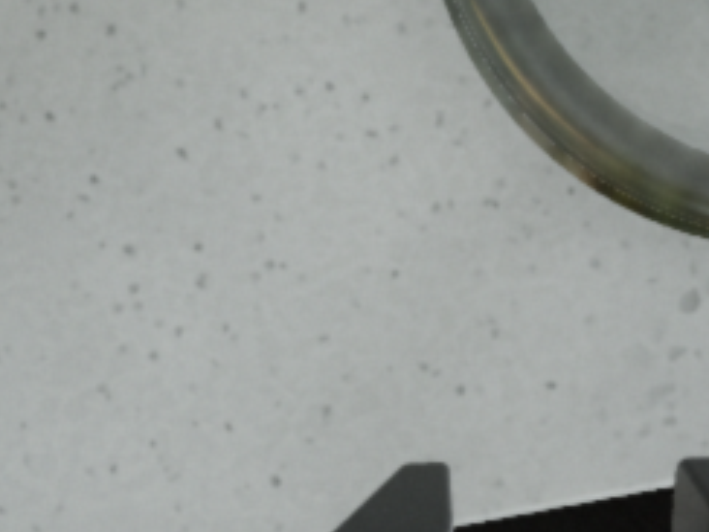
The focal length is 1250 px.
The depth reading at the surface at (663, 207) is 13.6 cm.
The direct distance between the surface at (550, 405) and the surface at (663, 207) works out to 7.7 cm.
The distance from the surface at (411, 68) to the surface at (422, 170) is 1.7 cm.
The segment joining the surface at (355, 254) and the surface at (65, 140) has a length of 5.2 cm.
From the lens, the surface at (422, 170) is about 20.8 cm away.
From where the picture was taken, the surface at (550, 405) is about 20.6 cm away.
